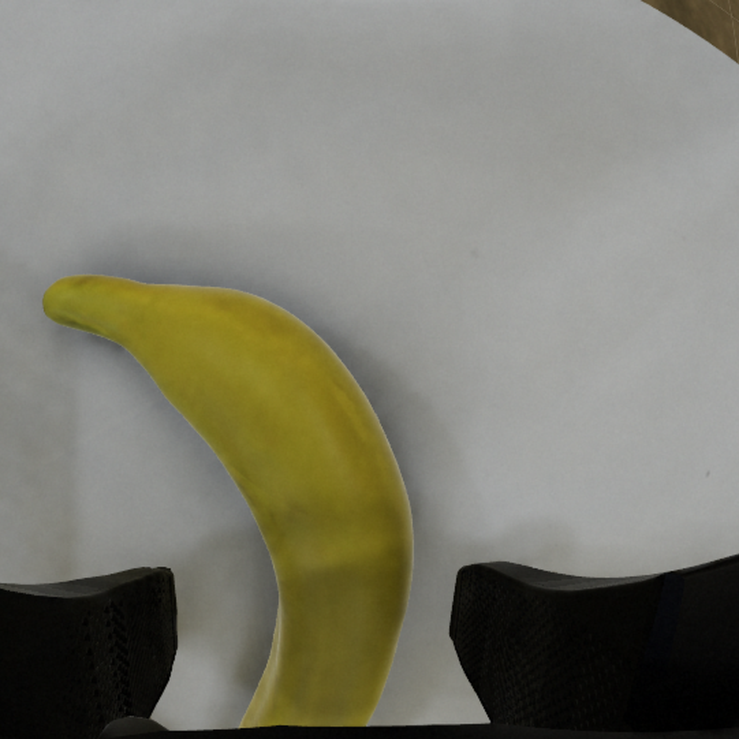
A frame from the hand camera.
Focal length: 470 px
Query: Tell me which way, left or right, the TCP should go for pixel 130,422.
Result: left
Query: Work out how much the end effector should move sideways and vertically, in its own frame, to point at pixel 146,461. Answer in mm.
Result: left 47mm, up 33mm
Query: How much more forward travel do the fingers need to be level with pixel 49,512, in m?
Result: 0.031m
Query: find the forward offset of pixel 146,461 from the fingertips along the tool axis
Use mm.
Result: 25mm
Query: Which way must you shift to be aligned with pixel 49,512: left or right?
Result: left
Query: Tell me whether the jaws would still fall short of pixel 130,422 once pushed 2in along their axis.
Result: nope
